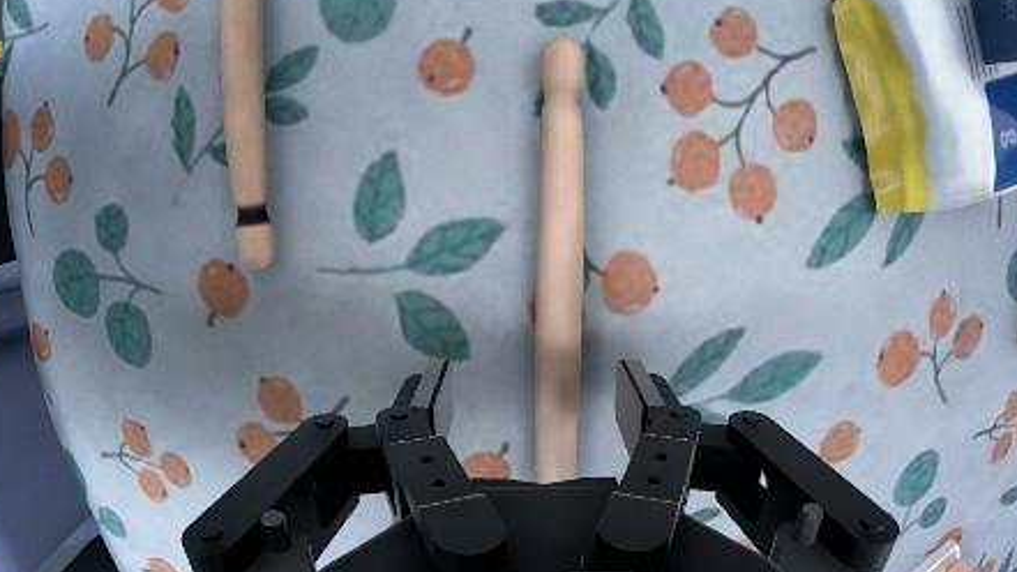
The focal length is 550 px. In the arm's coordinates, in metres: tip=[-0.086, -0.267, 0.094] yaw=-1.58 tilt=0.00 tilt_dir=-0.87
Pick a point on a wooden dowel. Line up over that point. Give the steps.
Wooden dowel: at (561, 356)
Where the gripper would land: (532, 352)
Offset right in the image: about 0.009 m
Offset up in the image: about 0.004 m
Image right, in the arm's axes = (cos(yaw), sin(yaw)) = (cos(-1.58), sin(-1.58)) = (-0.009, -1.000)
Image up, in the arm's axes = (-sin(yaw), cos(yaw)) = (1.000, -0.009)
Move = offset right * image right + offset up * image up = 0.009 * (-0.009, -1.000) + 0.004 * (1.000, -0.009) = (0.004, -0.009) m
Target = tip + move = (-0.086, -0.267) + (0.004, -0.009) = (-0.082, -0.276) m
Length of the move = sqrt(0.004^2 + (-0.009)^2) = 0.010 m
Already lined up (within 0.02 m)? 0.010 < 0.02, so yes
